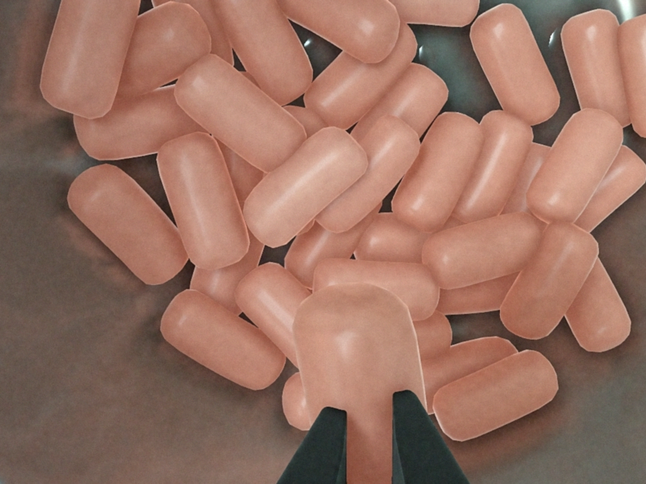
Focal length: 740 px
Looking at this photo, what's the depth of pixel x=372, y=3? I need it in metres. Leave out the unit.
0.208
Looking at this photo, what's the depth of pixel x=315, y=115? I need it in metres. Leave out the unit.
0.224
Looking at this photo, what's the depth of pixel x=117, y=22? I need it in metres. Leave out the unit.
0.192
Looking at this photo, what's the depth of pixel x=249, y=439? I need it in metres. Leave out the unit.
0.219
